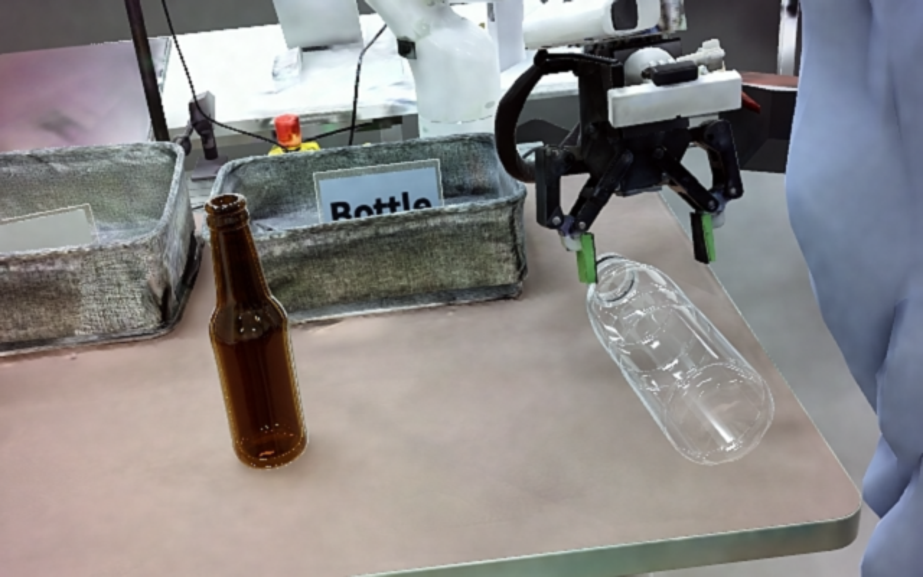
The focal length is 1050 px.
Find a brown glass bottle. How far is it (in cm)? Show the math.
Pixel: (273, 411)
Edges: (226, 193), (272, 468)
Apparent span = sqrt((272 - 226)^2 + (468 - 193)^2) = 279 px
True span: about 19.2 cm
Depth = focal length * true span / apparent span = 1050 * 19.2 / 279 = 72.3 cm
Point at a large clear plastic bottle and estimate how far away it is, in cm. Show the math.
Pixel: (703, 378)
Edges: (634, 389), (709, 321)
Apparent span = sqrt((709 - 634)^2 + (389 - 321)^2) = 101 px
True span: about 7.0 cm
Depth = focal length * true span / apparent span = 1050 * 7.0 / 101 = 72.8 cm
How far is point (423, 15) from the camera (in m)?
1.276
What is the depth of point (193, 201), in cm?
158.4
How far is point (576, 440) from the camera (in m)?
0.733
